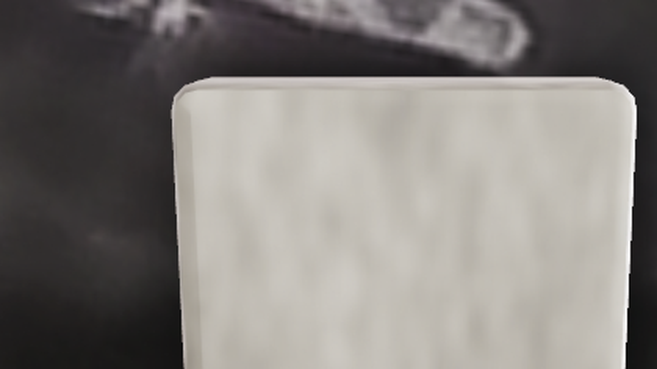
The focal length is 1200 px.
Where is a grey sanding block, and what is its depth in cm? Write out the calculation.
Pixel: (443, 329)
Opposite edges: (183, 351), (625, 351)
Apparent size = 625 - 183 = 442 px
Physical size ≈ 5.1 cm
Depth = focal length · physical size / apparent size = 1200 · 5.1 / 442 = 13.8 cm
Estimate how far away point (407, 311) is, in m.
0.137
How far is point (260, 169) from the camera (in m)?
0.133
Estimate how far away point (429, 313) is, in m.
0.137
